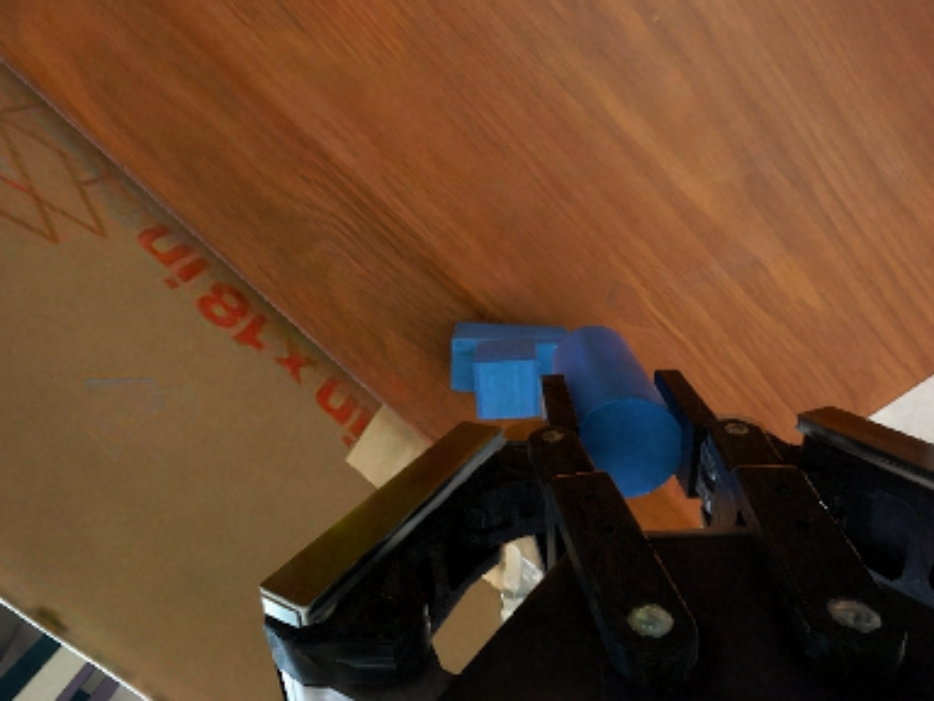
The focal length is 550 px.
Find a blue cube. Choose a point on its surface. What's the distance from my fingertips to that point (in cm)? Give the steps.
Where the fingertips would meet: pixel (607, 401), depth ≈ 17.1 cm
Blue cube: pixel (519, 385), depth ≈ 25.0 cm
Forward = object depth - fingertip depth = 25.0 - 17.1 = 7.9 cm
Right of the fingertips ≈ -2.3 cm
Down from the fingertips ≈ 0.0 cm
Straight-line distance = √(forward² + right² + down²) = √(7.9² + (-2.3)² + 0.0²) = 8.2 cm
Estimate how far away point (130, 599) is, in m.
0.202
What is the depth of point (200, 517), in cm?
23.6
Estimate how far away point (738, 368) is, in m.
0.304
